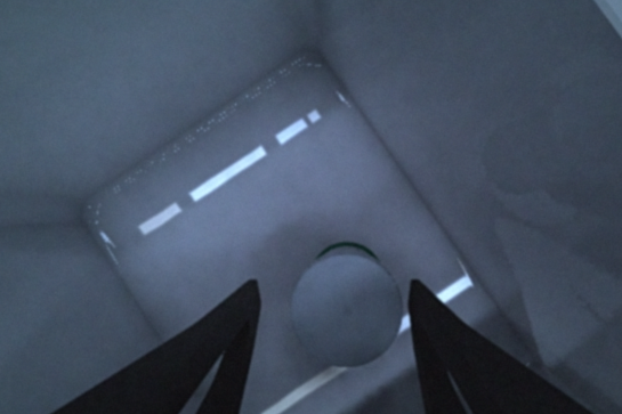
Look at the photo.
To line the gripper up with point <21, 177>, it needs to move 12.5 centimeters to the left.
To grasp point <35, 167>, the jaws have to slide left.
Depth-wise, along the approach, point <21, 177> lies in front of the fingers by 2.3 centimeters.
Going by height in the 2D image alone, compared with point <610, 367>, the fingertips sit higher.
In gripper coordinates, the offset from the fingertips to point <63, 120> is 9.8 centimeters to the left, 6.1 centimeters up and 2.3 centimeters forward.
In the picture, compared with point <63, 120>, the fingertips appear lower.
